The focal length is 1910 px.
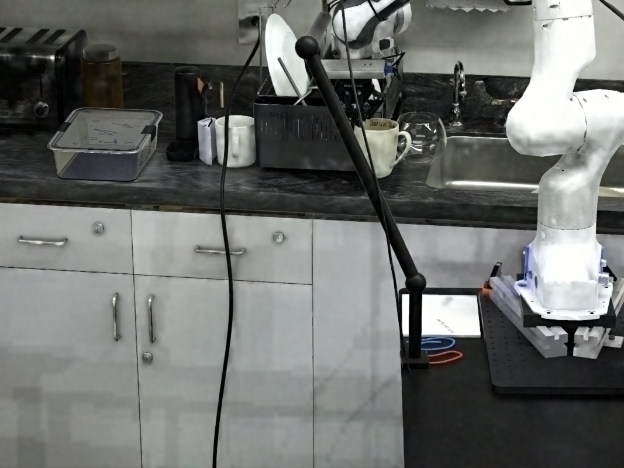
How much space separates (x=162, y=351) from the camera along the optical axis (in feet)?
13.86

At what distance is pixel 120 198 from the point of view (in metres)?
4.10

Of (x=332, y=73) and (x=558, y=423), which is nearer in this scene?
(x=558, y=423)

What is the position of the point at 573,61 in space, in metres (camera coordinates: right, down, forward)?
(0.476, -0.315, 3.482)

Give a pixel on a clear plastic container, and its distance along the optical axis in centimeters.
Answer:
(85, 141), 412.8 centimeters

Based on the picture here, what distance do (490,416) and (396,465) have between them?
0.94m

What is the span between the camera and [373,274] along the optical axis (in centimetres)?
407.4

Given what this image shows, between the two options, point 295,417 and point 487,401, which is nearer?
point 487,401

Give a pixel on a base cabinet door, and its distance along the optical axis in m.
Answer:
(61,322), 4.237 m

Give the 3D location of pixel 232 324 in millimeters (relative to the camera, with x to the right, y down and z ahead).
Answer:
(-174, 199, 4172)

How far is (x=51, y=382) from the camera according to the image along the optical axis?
4296mm

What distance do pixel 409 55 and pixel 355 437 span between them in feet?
3.06

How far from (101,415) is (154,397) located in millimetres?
135

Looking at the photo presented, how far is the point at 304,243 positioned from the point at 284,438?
47.2cm

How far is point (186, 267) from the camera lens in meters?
4.14

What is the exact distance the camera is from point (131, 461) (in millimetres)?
4334

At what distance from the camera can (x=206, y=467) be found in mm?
4309

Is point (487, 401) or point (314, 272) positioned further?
point (314, 272)

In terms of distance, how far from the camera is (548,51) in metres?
3.49
